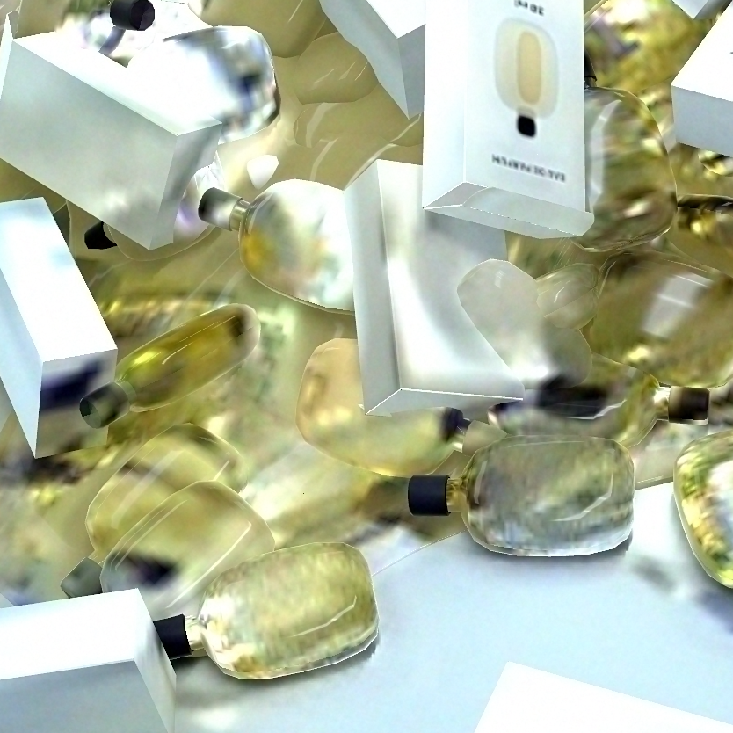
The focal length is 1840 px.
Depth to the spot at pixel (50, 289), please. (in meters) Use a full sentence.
The distance from the camera to the spot at pixel (50, 289) comes out to 0.689 m.
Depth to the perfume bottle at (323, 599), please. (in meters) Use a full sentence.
The distance from the camera to the perfume bottle at (323, 599) comes out to 0.622 m.
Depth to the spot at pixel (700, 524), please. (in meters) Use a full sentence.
The distance from the camera to the spot at pixel (700, 524) comes out to 0.620 m.
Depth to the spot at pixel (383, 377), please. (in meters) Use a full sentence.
The distance from the camera to the spot at pixel (383, 377) comes out to 0.651 m.
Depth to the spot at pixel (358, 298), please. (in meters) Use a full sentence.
The distance from the camera to the spot at pixel (358, 298) comes out to 0.674 m.
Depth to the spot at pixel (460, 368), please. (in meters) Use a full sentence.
The distance from the camera to the spot at pixel (460, 368) comes out to 0.653 m.
